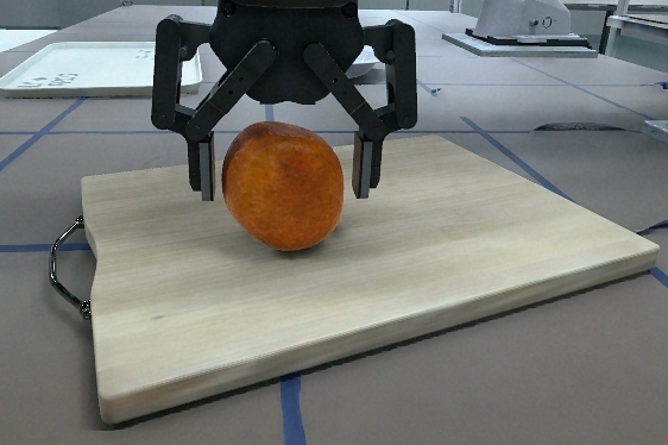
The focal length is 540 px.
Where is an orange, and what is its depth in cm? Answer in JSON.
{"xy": [288, 189], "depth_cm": 29.4}
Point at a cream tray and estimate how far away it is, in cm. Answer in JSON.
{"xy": [100, 74], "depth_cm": 81.8}
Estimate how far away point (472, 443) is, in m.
0.22
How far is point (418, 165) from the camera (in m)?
0.46
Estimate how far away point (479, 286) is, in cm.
29.1
